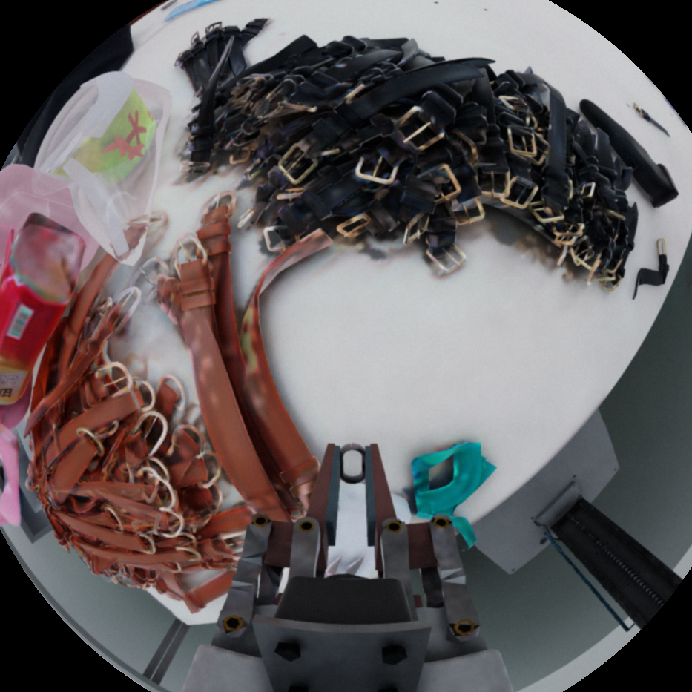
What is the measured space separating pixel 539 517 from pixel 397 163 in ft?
3.11

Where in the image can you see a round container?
(122, 173)

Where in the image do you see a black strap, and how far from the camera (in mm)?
[353, 117], 123 mm

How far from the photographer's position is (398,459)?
208mm

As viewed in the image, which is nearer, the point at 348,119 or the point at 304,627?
the point at 304,627

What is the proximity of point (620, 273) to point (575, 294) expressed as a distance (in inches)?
2.82

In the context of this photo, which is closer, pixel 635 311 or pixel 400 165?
pixel 400 165

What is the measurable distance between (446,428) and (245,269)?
205 millimetres

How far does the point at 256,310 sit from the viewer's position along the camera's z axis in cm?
18.1

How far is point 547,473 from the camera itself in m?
0.58

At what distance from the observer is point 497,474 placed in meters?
0.20

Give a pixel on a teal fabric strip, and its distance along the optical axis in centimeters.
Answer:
(426, 501), 19.3 centimeters

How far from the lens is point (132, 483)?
156 mm

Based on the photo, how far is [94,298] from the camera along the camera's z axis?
0.16 meters

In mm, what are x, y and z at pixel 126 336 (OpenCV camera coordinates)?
(-218, -10, 212)

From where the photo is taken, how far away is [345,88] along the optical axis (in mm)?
134

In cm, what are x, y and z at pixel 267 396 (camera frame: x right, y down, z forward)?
(-5.8, 3.7, 19.3)

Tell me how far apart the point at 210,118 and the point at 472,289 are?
0.27 m

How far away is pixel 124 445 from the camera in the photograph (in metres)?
0.18

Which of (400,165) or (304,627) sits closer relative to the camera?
(304,627)

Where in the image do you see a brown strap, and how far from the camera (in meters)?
(251, 480), 0.173 meters
